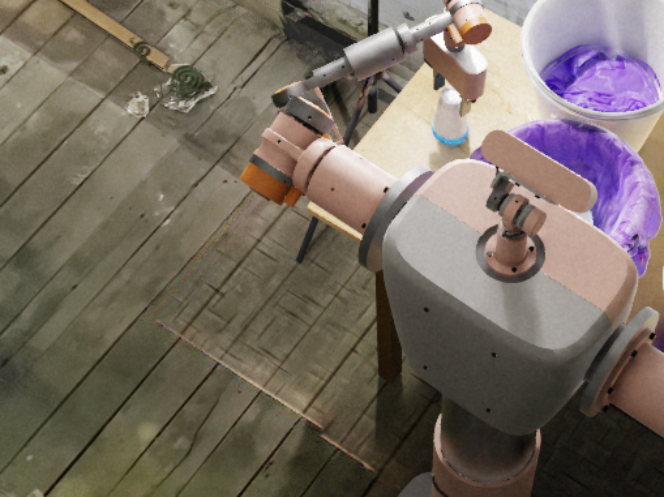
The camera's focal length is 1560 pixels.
- the large green mosquito coil seen at x=189, y=88–the white bucket seen at x=574, y=20 distance: 1.32 m
- closest to lens, the white bucket seen at x=574, y=20 or the large green mosquito coil seen at x=189, y=88: The white bucket
- the black stand seen at x=372, y=90 or the surface at x=626, y=412 nearer camera: The surface at x=626, y=412
- depth to the surface at x=470, y=108: 2.86 m
- estimated depth of the surface at x=392, y=339: 3.33 m
- depth reading for the surface at x=311, y=119: 2.22 m
- the surface at x=582, y=3 to the surface at x=315, y=148 depth separation: 0.64 m
